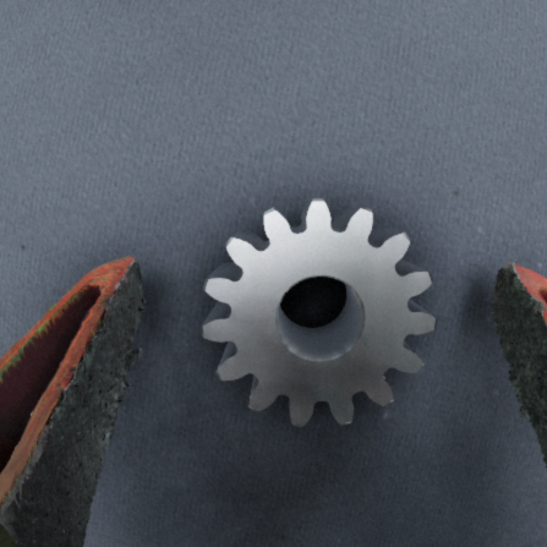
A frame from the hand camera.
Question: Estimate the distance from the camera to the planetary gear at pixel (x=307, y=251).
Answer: 9.2 cm

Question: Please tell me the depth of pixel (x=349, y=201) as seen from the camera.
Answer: 11.6 cm

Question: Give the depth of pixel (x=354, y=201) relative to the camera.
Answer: 11.6 cm

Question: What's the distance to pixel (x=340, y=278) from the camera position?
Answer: 9.3 cm

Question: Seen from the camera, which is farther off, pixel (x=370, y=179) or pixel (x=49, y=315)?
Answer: pixel (x=370, y=179)

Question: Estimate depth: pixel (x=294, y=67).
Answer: 11.3 cm

